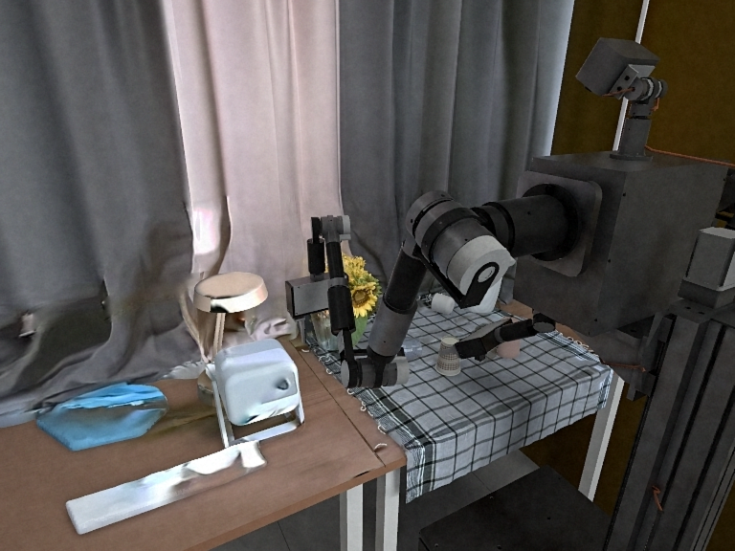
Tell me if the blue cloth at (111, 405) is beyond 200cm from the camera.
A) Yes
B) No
B)

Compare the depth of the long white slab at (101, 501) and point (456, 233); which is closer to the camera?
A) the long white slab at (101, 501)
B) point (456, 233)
B)

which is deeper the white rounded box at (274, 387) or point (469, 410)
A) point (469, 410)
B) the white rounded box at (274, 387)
A)

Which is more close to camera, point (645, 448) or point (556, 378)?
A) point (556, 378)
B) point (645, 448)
B)

